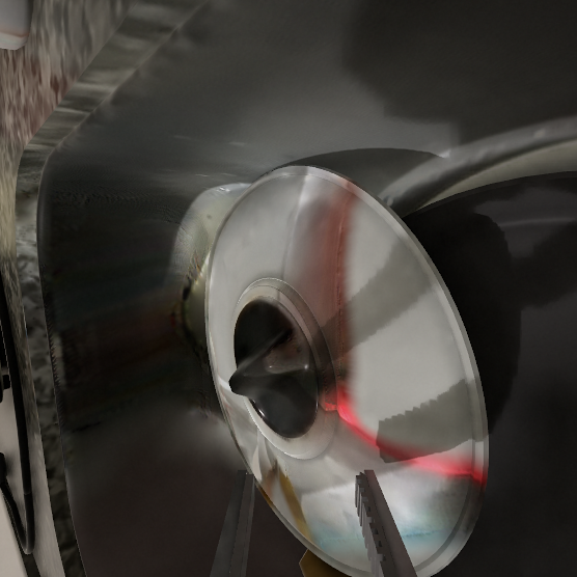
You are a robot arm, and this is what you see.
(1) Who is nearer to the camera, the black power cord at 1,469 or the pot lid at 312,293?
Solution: the pot lid
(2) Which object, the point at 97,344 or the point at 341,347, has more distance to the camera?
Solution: the point at 97,344
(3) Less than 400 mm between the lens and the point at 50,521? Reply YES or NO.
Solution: YES
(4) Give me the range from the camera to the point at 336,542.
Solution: 171 mm
